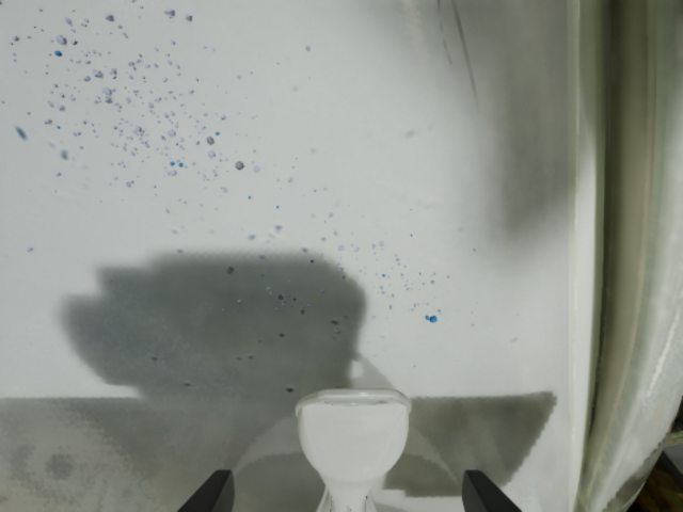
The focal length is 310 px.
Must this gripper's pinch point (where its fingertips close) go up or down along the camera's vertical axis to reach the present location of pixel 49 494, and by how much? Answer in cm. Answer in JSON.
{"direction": "down", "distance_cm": 5.2}

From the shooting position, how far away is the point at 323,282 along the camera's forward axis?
0.251 ft

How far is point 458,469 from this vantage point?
0.136m

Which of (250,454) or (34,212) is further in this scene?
(250,454)

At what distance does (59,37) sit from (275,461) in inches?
5.77

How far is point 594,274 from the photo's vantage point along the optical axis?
0.376 feet

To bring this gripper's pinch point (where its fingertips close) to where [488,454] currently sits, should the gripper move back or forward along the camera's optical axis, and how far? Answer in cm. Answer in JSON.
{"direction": "forward", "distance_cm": 4.4}

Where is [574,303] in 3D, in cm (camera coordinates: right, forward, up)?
(7.0, 9.4, -1.4)

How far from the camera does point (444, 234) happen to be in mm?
70

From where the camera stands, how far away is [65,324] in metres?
0.085

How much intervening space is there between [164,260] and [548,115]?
0.288ft

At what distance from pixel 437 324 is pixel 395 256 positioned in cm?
2.7

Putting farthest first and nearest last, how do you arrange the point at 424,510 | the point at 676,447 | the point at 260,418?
the point at 676,447 → the point at 424,510 → the point at 260,418

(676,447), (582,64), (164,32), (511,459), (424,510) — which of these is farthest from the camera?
(676,447)

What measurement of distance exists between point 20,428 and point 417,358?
0.147 meters

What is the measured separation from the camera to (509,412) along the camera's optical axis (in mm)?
112

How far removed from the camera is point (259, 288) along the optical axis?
78 mm

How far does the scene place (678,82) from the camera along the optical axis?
69 millimetres

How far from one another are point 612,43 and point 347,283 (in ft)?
0.291

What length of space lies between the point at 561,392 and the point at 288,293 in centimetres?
10.8

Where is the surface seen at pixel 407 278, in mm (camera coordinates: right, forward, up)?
(16, 76, -6)

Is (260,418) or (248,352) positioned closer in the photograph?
(248,352)

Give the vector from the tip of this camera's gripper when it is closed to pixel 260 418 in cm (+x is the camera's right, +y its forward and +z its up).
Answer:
(-3.1, 2.7, 0.4)

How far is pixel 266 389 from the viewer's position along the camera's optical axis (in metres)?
0.102

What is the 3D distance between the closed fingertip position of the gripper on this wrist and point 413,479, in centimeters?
7.5

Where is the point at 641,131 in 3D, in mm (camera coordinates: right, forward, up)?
(80, 83, 33)

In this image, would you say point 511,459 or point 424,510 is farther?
point 424,510
